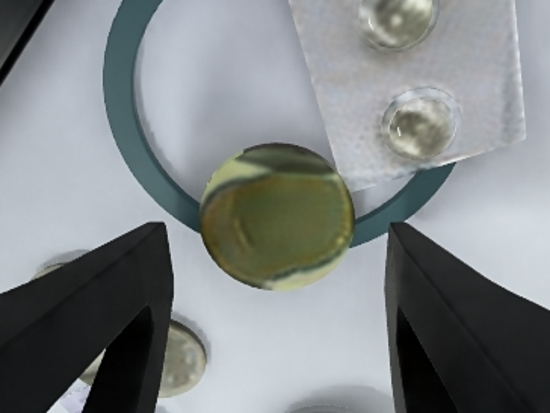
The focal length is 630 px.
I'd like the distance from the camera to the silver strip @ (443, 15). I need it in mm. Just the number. 90
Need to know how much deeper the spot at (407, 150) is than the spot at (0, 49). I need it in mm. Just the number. 34
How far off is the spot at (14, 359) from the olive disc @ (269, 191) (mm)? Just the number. 58
